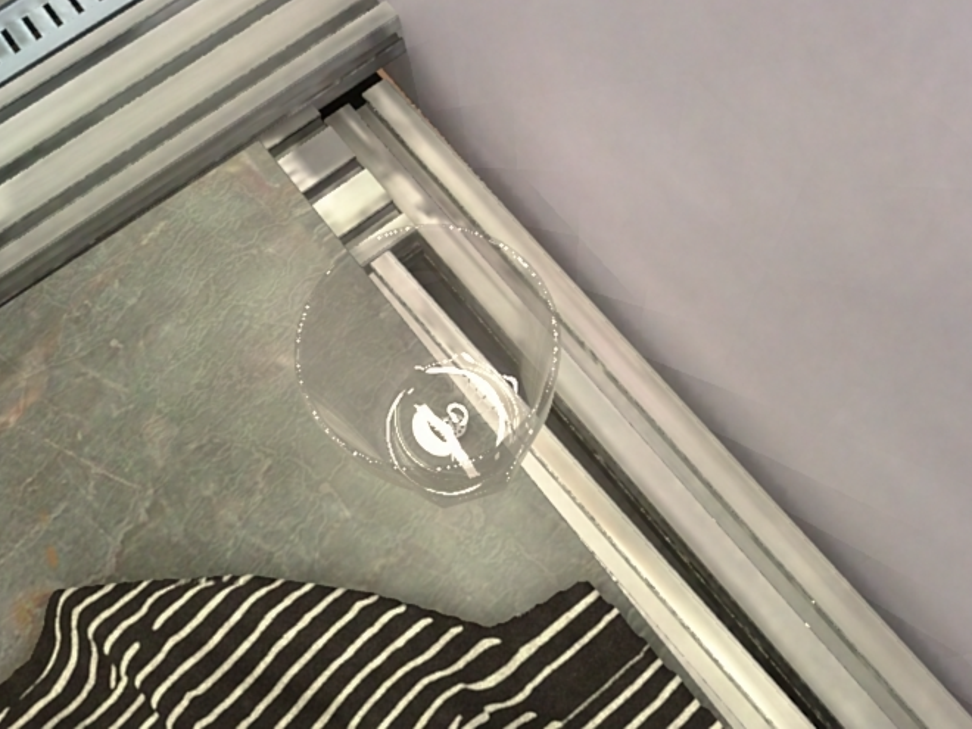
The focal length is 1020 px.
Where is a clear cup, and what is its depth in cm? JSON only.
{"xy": [411, 361], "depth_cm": 39.8}
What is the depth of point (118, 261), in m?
0.44
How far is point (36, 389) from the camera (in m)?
0.42
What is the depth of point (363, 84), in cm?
56.3
